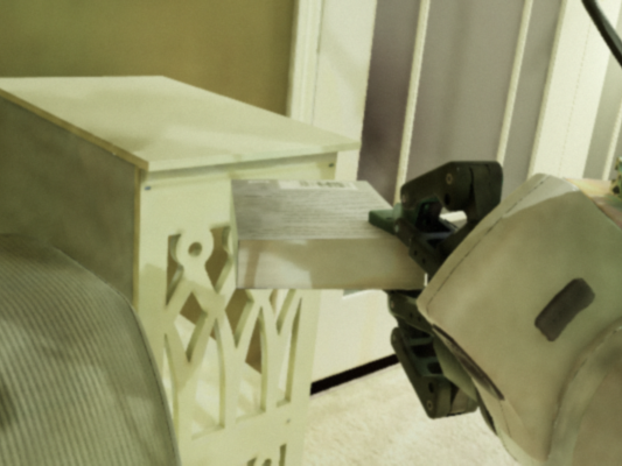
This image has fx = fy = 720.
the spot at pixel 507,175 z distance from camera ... 1881 millimetres
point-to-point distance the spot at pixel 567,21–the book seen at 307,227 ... 1630 millimetres
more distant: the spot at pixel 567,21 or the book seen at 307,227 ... the spot at pixel 567,21
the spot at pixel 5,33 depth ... 1002 millimetres
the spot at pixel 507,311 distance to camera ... 229 millimetres
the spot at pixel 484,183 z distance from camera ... 343 millimetres
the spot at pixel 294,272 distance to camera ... 398 millimetres
